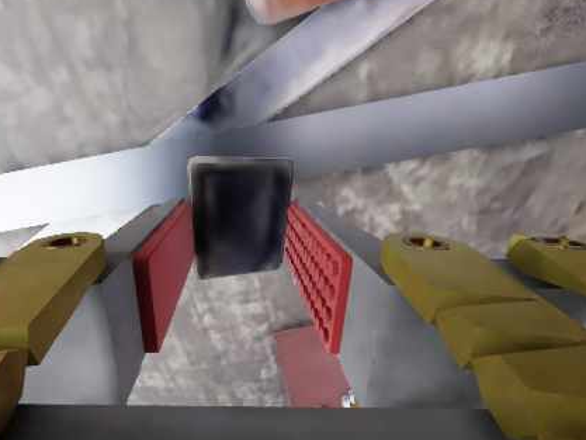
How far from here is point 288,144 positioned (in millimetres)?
151

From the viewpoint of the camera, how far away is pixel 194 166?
9.2cm

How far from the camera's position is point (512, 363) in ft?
0.072

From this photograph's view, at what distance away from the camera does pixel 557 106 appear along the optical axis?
0.174m

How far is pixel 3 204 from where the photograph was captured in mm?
127

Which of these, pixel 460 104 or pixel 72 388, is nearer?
pixel 72 388

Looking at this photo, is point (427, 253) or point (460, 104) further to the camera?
point (460, 104)

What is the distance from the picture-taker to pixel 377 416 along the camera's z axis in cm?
2.1

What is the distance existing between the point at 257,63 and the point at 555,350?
14.4 cm

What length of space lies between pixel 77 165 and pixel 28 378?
13.0 cm

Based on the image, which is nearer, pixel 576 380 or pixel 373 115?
pixel 576 380

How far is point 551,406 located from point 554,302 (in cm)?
3.4

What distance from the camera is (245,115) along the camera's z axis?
0.145 metres

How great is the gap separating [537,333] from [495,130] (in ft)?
0.558

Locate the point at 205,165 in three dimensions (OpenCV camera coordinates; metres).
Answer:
(-0.030, -0.017, 0.093)

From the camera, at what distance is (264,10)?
0.124 meters

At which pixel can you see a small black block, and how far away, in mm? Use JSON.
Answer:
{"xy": [256, 218], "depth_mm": 103}

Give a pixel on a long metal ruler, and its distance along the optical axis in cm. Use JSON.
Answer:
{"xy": [531, 103], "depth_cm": 17.1}

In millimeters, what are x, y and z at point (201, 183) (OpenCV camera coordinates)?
(-33, -12, 95)
